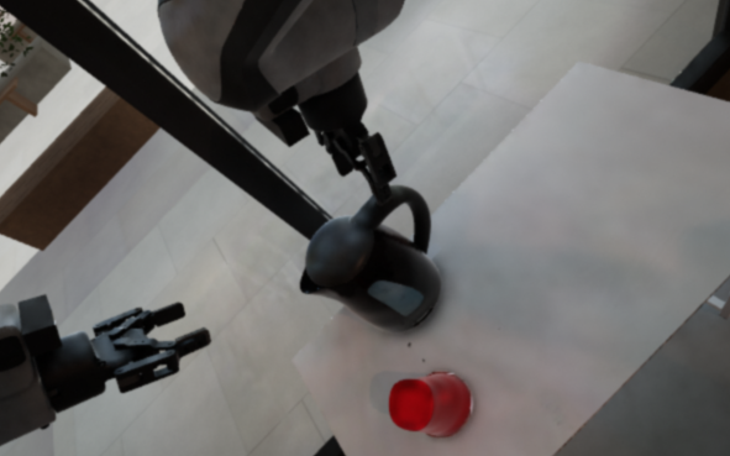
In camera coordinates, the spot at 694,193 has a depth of 57.9 centimeters.
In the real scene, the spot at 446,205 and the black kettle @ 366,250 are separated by 28.1 centimeters, point to point.
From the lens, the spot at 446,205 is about 77.5 centimeters away.
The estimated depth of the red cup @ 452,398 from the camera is 55.1 centimeters.
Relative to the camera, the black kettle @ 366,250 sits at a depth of 55.2 centimeters.
